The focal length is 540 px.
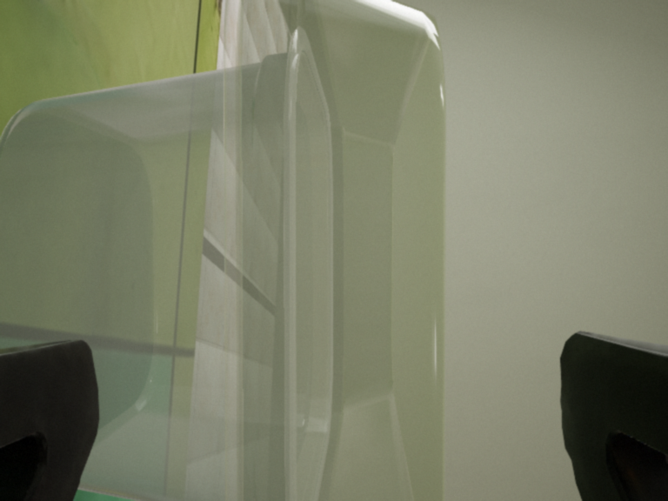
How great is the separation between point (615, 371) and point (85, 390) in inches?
2.63

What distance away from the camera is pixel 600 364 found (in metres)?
0.065

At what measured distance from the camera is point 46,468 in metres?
0.063

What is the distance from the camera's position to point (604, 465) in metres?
0.064

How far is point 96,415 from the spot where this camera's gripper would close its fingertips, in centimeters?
3.3

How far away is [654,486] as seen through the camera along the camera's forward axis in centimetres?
6.1

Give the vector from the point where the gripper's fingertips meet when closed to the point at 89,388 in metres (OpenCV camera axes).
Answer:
(-0.033, 0.001, -0.002)

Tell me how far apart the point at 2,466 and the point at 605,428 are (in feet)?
0.230

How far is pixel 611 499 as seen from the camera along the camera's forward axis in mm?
62

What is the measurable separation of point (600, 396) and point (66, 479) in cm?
6.6

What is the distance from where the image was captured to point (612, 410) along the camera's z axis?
6.2 cm

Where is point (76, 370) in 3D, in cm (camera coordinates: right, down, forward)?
(-3.4, 1.6, 7.1)

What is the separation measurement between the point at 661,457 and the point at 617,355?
14 mm

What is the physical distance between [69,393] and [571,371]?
6.6 centimetres

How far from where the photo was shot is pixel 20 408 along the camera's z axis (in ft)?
0.191

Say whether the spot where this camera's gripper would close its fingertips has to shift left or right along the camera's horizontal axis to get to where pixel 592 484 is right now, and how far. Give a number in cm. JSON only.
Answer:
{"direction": "right", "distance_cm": 3.2}

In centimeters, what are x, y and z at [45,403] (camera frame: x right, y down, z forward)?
(-3.3, 1.8, 6.3)

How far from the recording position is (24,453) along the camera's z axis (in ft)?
0.207

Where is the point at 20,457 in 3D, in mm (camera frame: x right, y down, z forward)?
(-36, 24, 63)

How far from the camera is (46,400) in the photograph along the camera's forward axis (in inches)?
2.49
